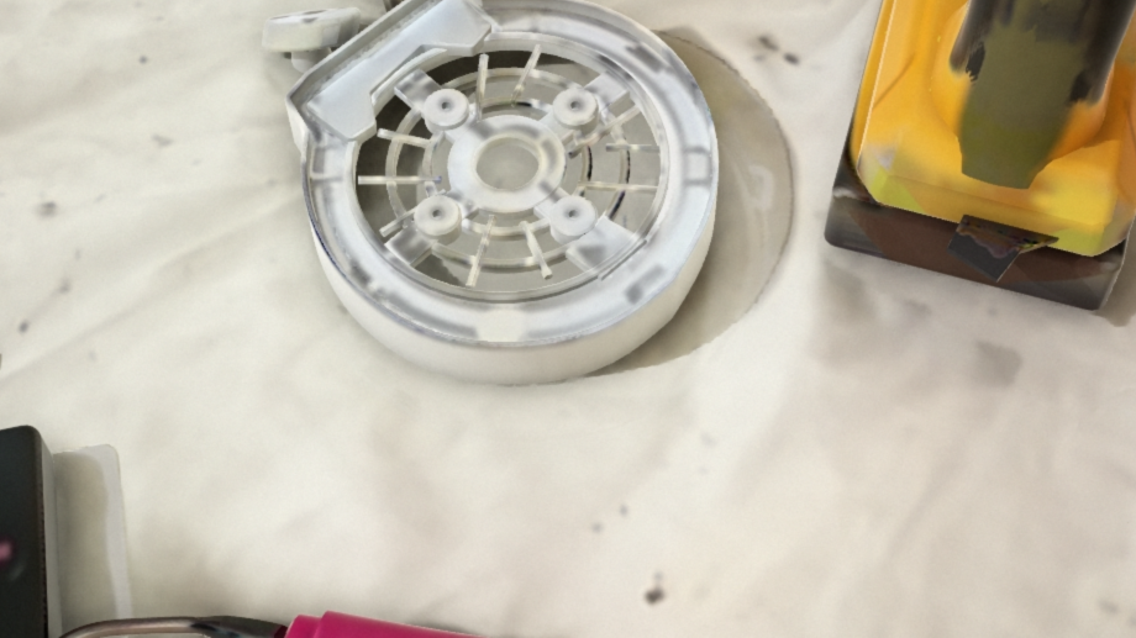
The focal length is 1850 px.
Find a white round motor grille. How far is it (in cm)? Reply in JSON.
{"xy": [559, 335], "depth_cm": 46.7}
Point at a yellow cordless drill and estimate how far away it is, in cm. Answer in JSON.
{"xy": [1046, 133], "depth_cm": 43.2}
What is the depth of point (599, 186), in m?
0.490
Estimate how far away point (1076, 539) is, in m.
0.443
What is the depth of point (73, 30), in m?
0.559
